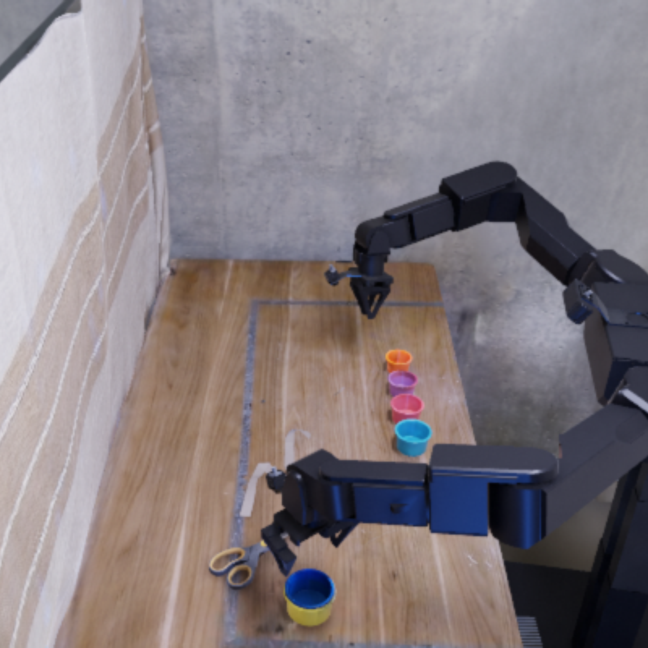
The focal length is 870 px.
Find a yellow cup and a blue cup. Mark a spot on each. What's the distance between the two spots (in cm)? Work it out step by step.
Yellow cup: pixel (310, 614), depth ≈ 137.6 cm
Blue cup: pixel (300, 593), depth ≈ 144.0 cm
Offset across the image ≈ 1.9 cm
Depth offset = 144.0 − 137.6 = 6.4 cm
Distance = √(offset across the image² + depth offset²) = √(1.9² + 6.4²) = 6.7 cm
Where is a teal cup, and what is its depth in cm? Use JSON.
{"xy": [422, 433], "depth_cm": 177.1}
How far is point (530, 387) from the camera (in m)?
2.633
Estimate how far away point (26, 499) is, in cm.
112.2
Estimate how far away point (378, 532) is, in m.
1.571
